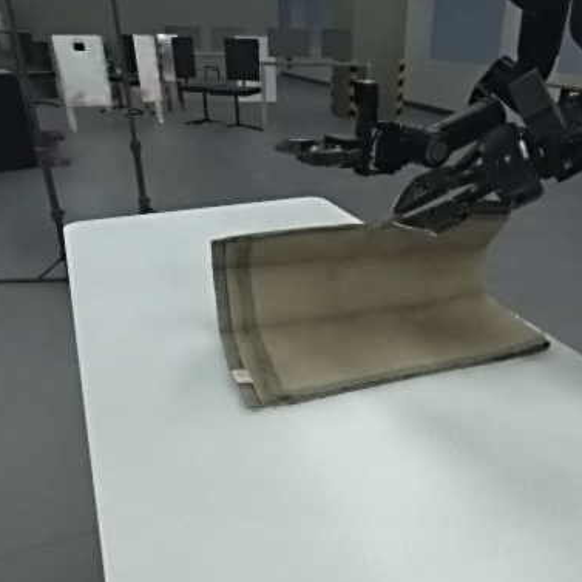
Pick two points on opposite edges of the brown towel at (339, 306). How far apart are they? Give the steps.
Physical size ~ 40.3 cm
Edges: (219, 327), (484, 283)
Size in pixels = sqrt((484 - 219)**2 + (327 - 283)**2) = 269 px
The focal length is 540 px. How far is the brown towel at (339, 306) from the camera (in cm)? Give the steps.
Distance from the camera = focal length * physical size / size in pixels = 540 * 40.3 / 269 = 80.9 cm
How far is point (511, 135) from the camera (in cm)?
59.9
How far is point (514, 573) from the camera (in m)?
0.423
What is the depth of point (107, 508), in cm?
47.1
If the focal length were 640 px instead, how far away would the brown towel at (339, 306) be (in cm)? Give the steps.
Distance from the camera = focal length * physical size / size in pixels = 640 * 40.3 / 269 = 95.9 cm
